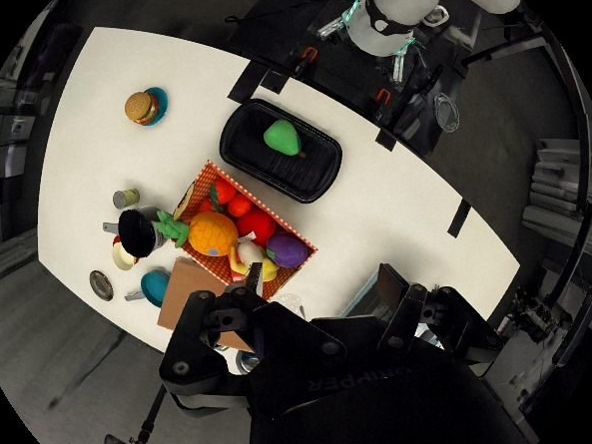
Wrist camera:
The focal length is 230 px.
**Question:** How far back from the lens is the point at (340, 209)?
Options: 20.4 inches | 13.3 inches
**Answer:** 20.4 inches

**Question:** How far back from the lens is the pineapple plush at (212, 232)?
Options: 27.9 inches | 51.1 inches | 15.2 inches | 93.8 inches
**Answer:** 15.2 inches

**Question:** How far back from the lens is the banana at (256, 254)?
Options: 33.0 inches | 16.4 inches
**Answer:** 16.4 inches

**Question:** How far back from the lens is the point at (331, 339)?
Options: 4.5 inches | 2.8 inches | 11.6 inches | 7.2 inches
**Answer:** 2.8 inches

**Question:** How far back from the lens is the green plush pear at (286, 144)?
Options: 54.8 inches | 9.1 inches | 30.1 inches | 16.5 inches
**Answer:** 16.5 inches

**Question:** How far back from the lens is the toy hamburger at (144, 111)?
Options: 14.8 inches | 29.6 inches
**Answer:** 14.8 inches

